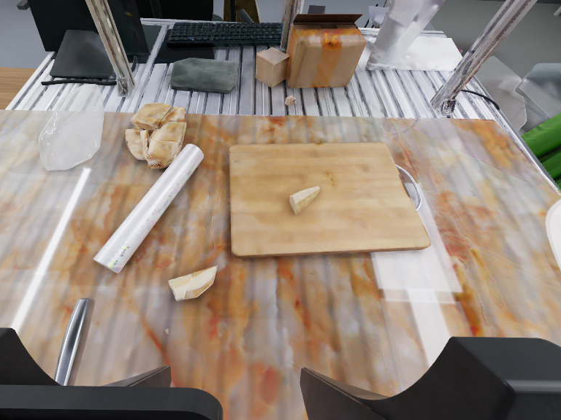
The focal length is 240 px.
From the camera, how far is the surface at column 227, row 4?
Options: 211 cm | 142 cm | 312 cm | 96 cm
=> 142 cm
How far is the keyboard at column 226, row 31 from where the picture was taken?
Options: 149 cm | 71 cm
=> 71 cm
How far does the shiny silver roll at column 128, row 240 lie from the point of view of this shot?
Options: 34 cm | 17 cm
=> 34 cm
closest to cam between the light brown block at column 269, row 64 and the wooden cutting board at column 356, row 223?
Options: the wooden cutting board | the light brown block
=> the wooden cutting board
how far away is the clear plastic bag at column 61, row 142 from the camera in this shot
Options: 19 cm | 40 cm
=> 40 cm
